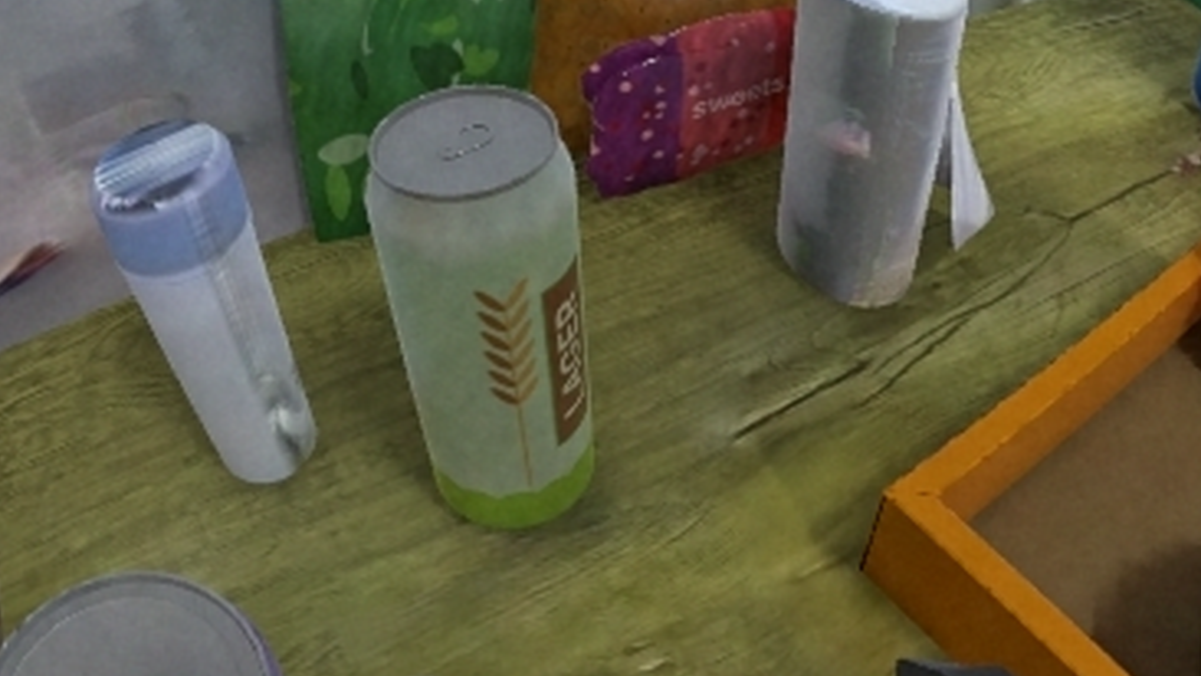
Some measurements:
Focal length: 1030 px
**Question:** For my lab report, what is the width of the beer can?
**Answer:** 60 millimeters.

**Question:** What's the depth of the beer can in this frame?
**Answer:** 278 millimeters.

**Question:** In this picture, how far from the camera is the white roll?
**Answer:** 368 millimeters.

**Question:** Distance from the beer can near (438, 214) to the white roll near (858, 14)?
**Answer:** 189 millimeters.

